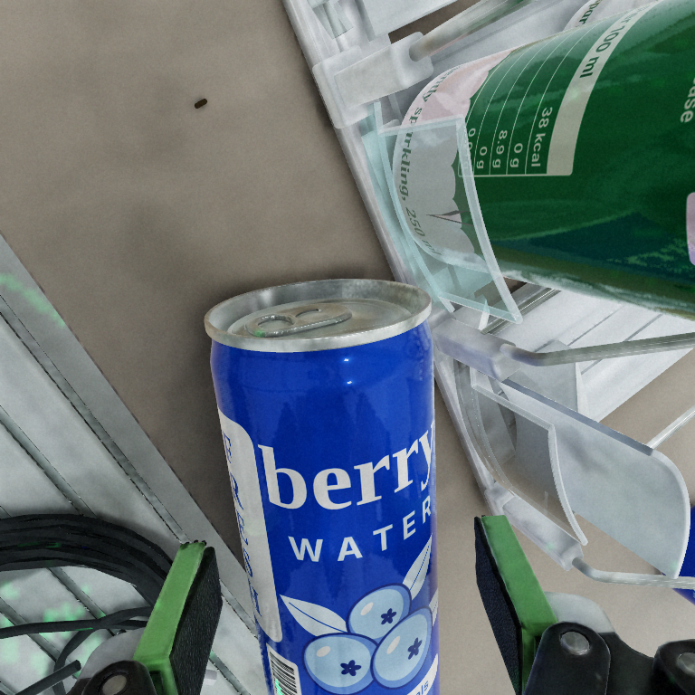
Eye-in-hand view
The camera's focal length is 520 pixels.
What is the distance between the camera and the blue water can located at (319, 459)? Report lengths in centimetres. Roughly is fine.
10 centimeters.
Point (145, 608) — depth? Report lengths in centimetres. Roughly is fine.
30 centimeters.
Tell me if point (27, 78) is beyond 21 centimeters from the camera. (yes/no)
No.
